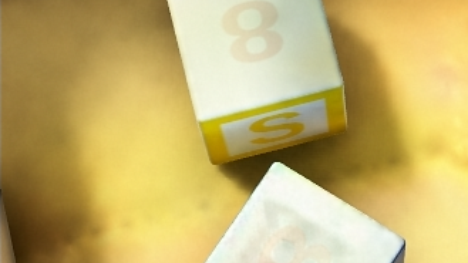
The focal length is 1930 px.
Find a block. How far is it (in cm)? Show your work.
Location: (259, 64)
Opposite edges: (186, 76), (332, 40)
Size in pixels = sqrt((332 - 186)^2 + (76 - 40)^2) = 150 px
Real size: about 2.9 cm
Depth = focal length * real size / size in pixels = 1930 * 2.9 / 150 = 37.3 cm
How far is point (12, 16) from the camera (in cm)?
40.9
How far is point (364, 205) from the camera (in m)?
0.398
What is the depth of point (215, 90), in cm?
37.3
